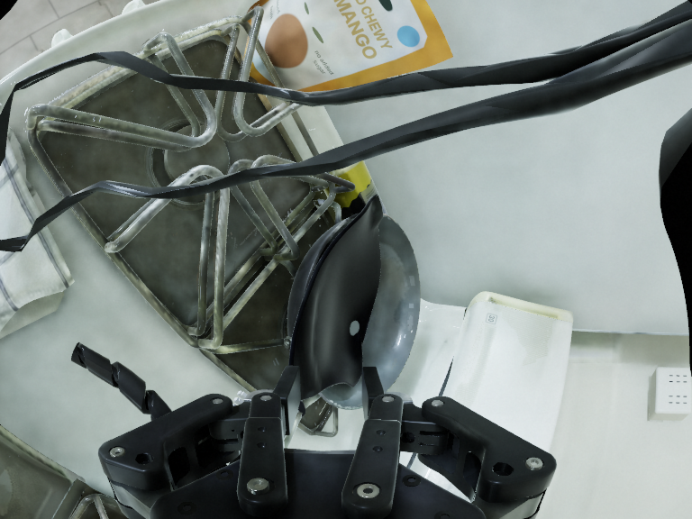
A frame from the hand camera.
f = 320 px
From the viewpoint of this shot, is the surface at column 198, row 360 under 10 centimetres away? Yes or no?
no
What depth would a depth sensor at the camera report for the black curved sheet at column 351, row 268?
31.4 centimetres
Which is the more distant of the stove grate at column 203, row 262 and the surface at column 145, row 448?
the stove grate at column 203, row 262
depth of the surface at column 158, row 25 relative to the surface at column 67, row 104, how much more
4.3 centimetres
